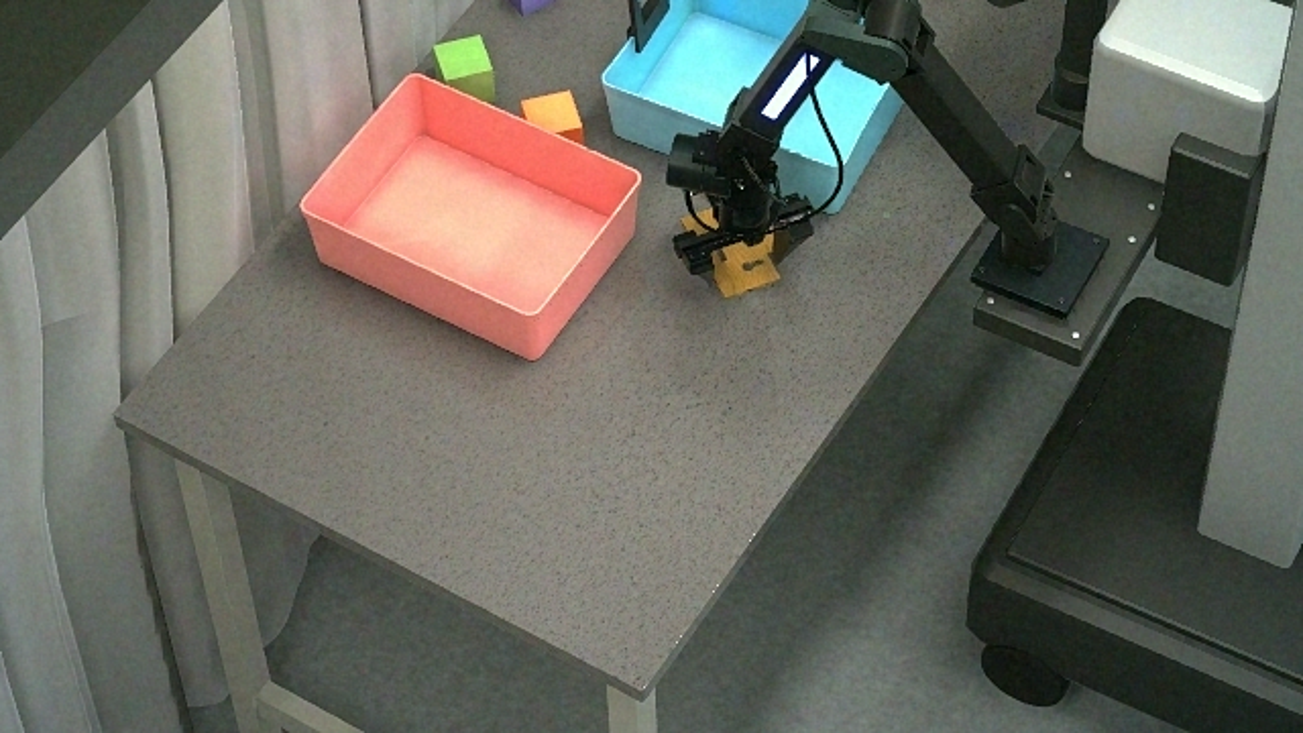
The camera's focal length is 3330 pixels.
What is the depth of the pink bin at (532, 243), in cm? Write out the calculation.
Actual span: about 34.7 cm
Edge pixels: (342, 152), (604, 276)
Apparent span = sqrt((604 - 342)^2 + (276 - 152)^2) = 290 px
Distance from the camera = focal length * actual span / apparent span = 3330 * 34.7 / 290 = 398.5 cm
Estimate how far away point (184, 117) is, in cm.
373.0
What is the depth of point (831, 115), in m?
4.095
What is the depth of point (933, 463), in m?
4.711
